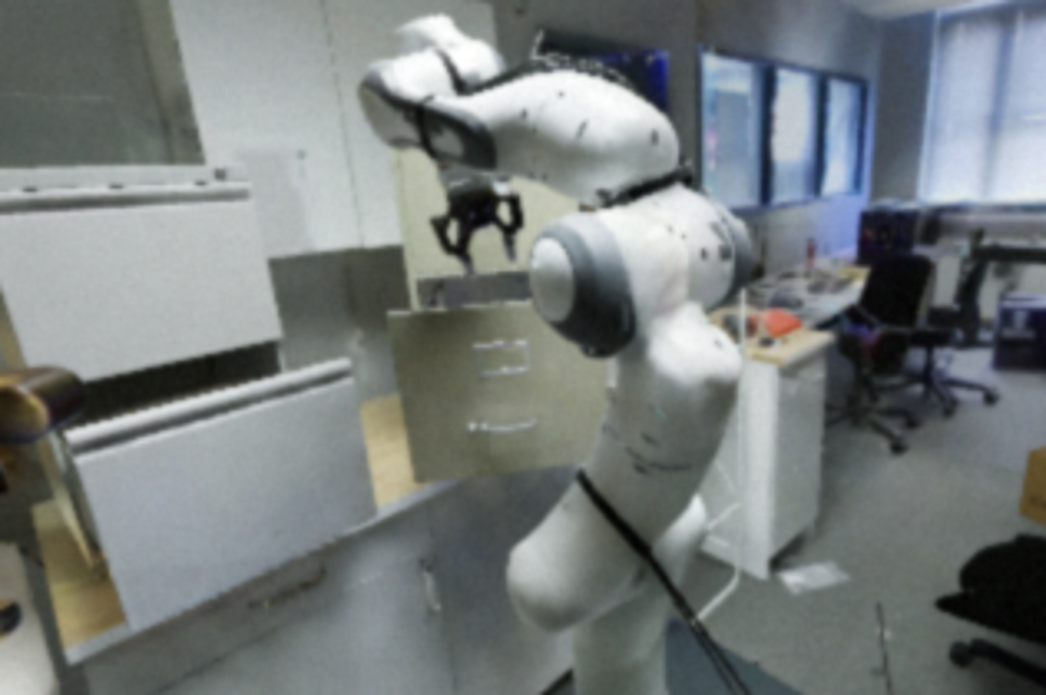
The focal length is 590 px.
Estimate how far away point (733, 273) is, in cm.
53.2
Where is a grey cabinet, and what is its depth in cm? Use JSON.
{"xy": [196, 425], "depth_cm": 84.6}
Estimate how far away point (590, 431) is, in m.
1.043
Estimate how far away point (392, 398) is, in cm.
184.3
